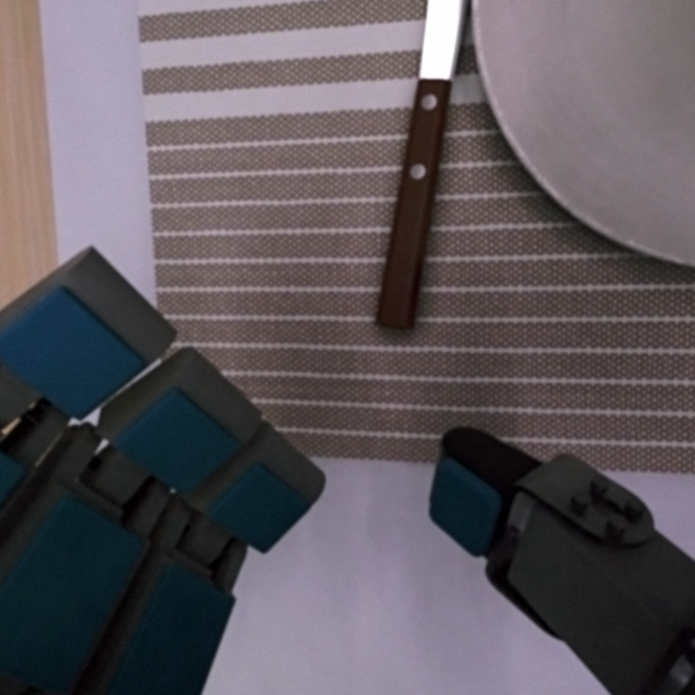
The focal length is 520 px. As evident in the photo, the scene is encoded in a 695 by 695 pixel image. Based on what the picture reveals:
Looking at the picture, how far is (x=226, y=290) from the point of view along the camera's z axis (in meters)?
0.236

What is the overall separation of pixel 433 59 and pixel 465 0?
0.080 ft

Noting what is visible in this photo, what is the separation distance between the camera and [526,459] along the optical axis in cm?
13.1

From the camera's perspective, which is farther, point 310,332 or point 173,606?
point 310,332

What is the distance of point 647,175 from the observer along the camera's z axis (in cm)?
19.9

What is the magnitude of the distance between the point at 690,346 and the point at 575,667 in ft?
0.486

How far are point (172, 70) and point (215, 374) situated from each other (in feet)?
0.583

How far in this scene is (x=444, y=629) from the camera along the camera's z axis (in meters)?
0.234

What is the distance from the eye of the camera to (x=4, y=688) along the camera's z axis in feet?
0.305

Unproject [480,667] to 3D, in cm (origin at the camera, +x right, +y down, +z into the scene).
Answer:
(6.1, 14.6, 23.3)

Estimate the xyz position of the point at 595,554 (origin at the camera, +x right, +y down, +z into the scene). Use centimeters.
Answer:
(5.0, 4.2, 10.4)

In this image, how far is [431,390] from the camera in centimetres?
22.5

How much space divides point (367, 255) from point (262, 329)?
5.8cm

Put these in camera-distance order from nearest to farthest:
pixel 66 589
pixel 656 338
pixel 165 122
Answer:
pixel 66 589 < pixel 656 338 < pixel 165 122

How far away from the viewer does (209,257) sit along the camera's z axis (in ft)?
0.773

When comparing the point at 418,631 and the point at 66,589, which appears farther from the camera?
the point at 418,631

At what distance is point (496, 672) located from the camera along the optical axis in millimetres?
232
